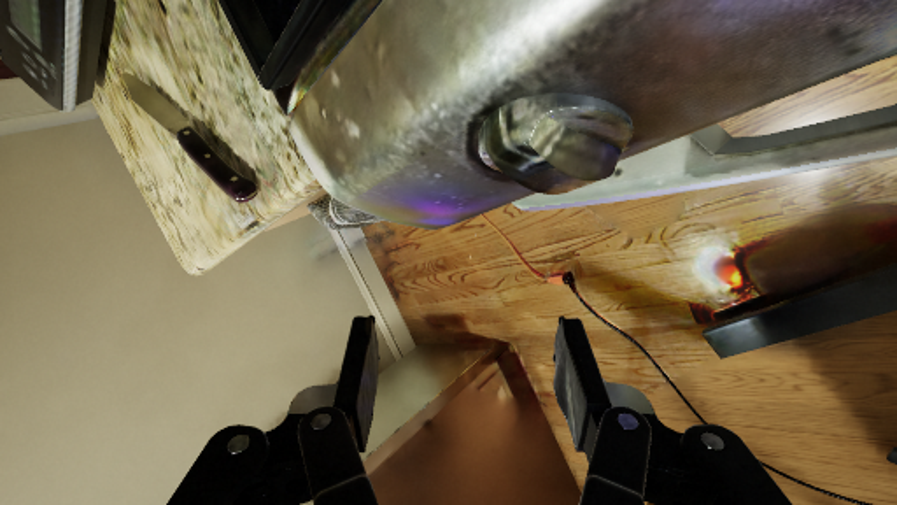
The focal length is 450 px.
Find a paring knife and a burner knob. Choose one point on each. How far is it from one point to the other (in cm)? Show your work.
Paring knife: at (214, 163), depth ~ 31.0 cm
Burner knob: at (594, 141), depth ~ 14.4 cm
Offset across the image ~ 21.0 cm
Depth offset = 31.0 - 14.4 = 16.6 cm
Straight-line distance = sqrt(offset across the image**2 + depth offset**2) = sqrt(21.0**2 + 16.6**2) = 26.8 cm
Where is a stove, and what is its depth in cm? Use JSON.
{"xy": [281, 64], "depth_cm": 17.9}
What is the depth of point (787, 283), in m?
0.95
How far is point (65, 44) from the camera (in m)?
0.35
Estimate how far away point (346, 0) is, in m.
0.16
